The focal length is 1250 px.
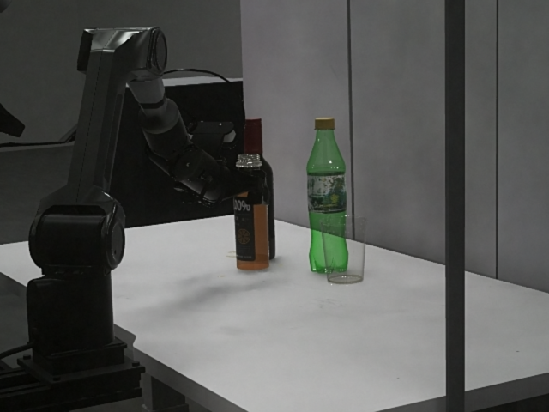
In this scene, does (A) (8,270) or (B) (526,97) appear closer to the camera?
(B) (526,97)

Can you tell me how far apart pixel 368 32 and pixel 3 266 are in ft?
2.412

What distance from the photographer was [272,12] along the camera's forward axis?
7.881 ft

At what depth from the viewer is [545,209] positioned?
1.778 m

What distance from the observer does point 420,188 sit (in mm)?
2038

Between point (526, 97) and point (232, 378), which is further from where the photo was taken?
point (526, 97)

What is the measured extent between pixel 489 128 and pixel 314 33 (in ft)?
1.698

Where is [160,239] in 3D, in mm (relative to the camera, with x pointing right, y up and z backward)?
(-211, -61, -2321)

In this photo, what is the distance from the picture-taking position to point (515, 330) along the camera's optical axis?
1.602 meters

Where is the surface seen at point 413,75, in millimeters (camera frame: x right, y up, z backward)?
(225, 211, -2019)

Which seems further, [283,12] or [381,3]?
[283,12]

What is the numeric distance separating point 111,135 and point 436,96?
2.227 ft

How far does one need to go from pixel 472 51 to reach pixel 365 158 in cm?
35.8

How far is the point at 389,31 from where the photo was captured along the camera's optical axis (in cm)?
206.7

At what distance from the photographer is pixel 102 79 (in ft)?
4.853

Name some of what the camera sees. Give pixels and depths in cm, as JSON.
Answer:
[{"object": "transparent cup", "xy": [348, 264], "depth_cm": 187.7}]

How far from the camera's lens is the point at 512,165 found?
182.8cm

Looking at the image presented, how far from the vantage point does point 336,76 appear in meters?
2.222
